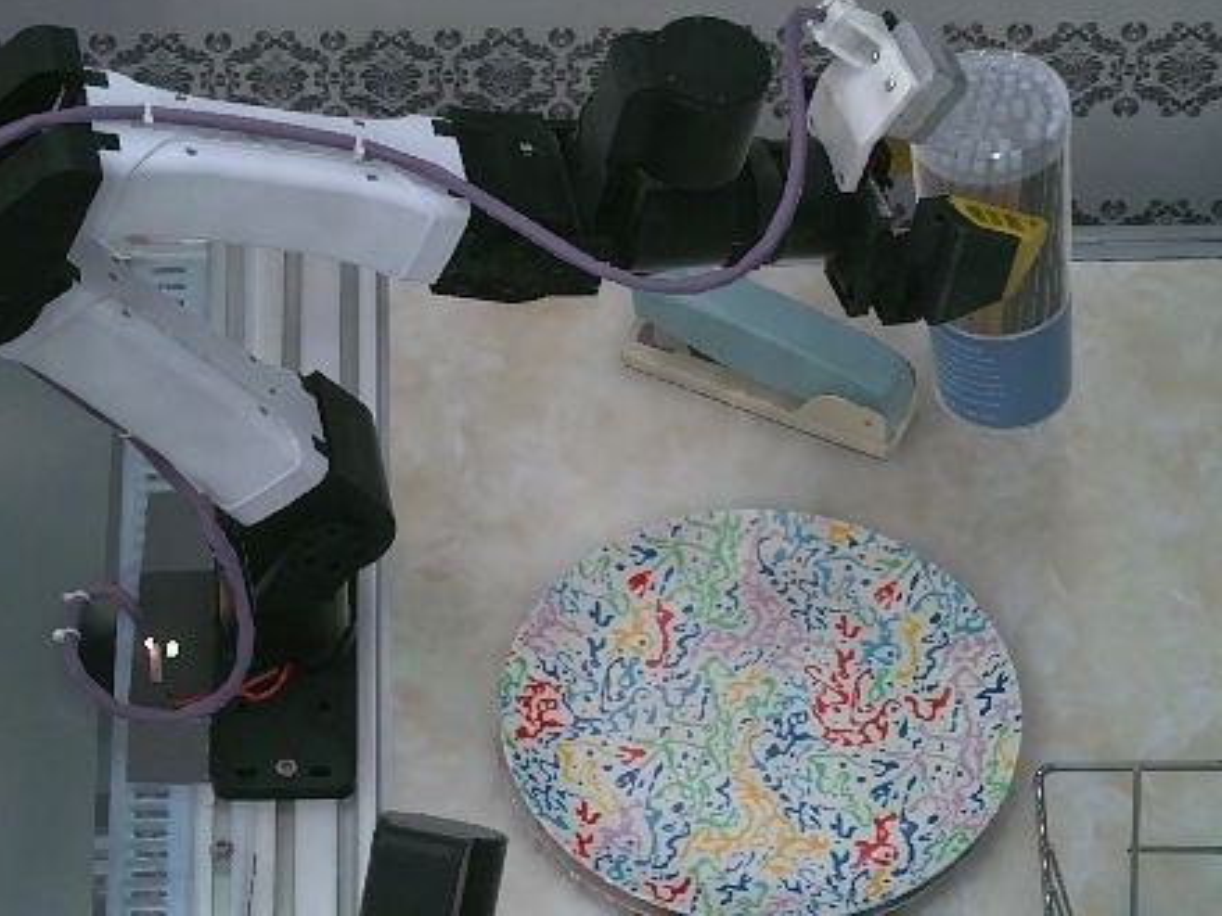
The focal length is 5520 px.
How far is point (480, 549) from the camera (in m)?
2.767
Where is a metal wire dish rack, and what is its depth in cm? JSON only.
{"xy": [1217, 767], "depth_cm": 253.5}
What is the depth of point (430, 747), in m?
2.685
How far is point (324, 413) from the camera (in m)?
2.614
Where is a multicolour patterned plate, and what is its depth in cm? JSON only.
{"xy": [655, 741], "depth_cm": 267.2}
